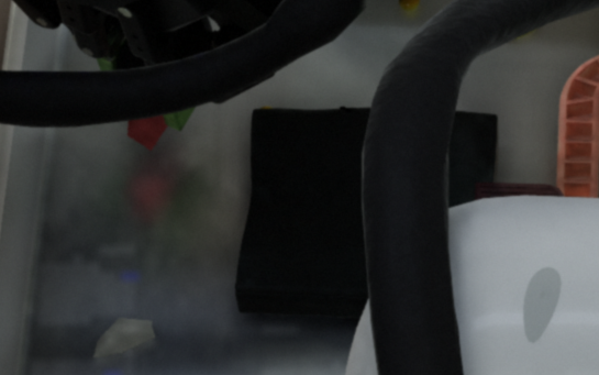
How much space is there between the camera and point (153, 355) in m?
2.02

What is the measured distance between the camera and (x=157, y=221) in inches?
80.91

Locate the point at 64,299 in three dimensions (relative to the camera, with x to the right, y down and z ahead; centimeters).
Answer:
(-8.4, 4.0, 203.7)

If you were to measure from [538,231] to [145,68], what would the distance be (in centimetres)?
53.8

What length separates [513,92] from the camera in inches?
82.23

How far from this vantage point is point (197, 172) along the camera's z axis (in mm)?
2067

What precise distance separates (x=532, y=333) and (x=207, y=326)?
2.241ft

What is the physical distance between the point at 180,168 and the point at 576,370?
2.383ft

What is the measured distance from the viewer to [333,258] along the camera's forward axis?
2.02 metres

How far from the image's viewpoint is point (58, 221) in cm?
205.4

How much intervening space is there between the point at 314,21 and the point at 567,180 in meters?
0.20

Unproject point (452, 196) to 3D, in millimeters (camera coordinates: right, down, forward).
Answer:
(54, 3, 2035)

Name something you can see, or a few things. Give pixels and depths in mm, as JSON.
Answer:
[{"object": "pale scrap", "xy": [110, 341], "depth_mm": 2025}]

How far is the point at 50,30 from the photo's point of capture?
2.09 m

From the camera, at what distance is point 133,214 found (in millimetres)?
2056
